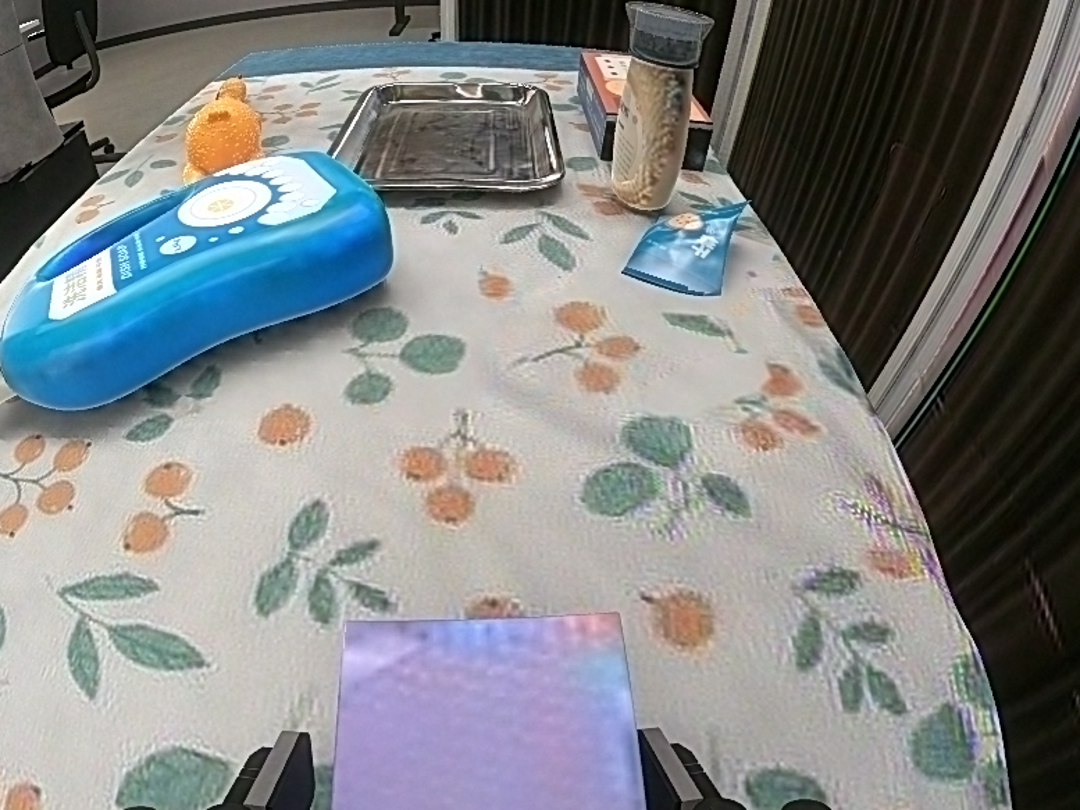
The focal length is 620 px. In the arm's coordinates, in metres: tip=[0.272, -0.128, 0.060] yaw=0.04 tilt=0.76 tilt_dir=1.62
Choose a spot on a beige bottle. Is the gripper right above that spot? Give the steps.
Beige bottle: at (652, 179)
Spot straight below the gripper: (469, 774)
Gap right in the picture ≈ 0.130 m
Gap up in the picture ≈ 0.350 m
Picture right, in the arm's axes = (cos(yaw), sin(yaw)) = (cos(0.04), sin(0.04)) = (0.999, 0.040)
Picture up, in the arm's axes = (-sin(yaw), cos(yaw)) = (-0.040, 0.999)
Move = gap right * picture right + gap up * picture up = 0.130 * (0.999, 0.040) + 0.350 * (-0.040, 0.999) = (0.116, 0.355) m
Target = tip + move = (0.272, -0.128) + (0.116, 0.355) = (0.388, 0.227) m
Length of the move = sqrt(0.116^2 + 0.355^2) = 0.373 m
Lined up (within 0.02 m)? 0.373 >= 0.02, so no
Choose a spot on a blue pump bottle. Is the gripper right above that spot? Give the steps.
Blue pump bottle: at (75, 310)
Spot straight below the gripper: (469, 774)
Gap right in the picture ≈ -0.185 m
Gap up in the picture ≈ 0.176 m
Picture right, in the arm's axes = (cos(yaw), sin(yaw)) = (cos(0.04), sin(0.04)) = (0.999, 0.040)
Picture up, in the arm's axes = (-sin(yaw), cos(yaw)) = (-0.040, 0.999)
Move = gap right * picture right + gap up * picture up = -0.185 * (0.999, 0.040) + 0.176 * (-0.040, 0.999) = (-0.192, 0.168) m
Target = tip + move = (0.272, -0.128) + (-0.192, 0.168) = (0.080, 0.040) m
Length of the move = sqrt((-0.192)^2 + 0.168^2) = 0.255 m
Lined up (within 0.02 m)? 0.255 >= 0.02, so no
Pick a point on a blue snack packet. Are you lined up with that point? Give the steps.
Blue snack packet: at (699, 246)
Spot straight below the gripper: (469, 774)
Gap right in the picture ≈ 0.148 m
Gap up in the picture ≈ 0.286 m
Picture right, in the arm's axes = (cos(yaw), sin(yaw)) = (cos(0.04), sin(0.04)) = (0.999, 0.040)
Picture up, in the arm's axes = (-sin(yaw), cos(yaw)) = (-0.040, 0.999)
Move = gap right * picture right + gap up * picture up = 0.148 * (0.999, 0.040) + 0.286 * (-0.040, 0.999) = (0.136, 0.292) m
Target = tip + move = (0.272, -0.128) + (0.136, 0.292) = (0.408, 0.164) m
Length of the move = sqrt(0.136^2 + 0.292^2) = 0.322 m
Lined up (within 0.02 m)? 0.322 >= 0.02, so no
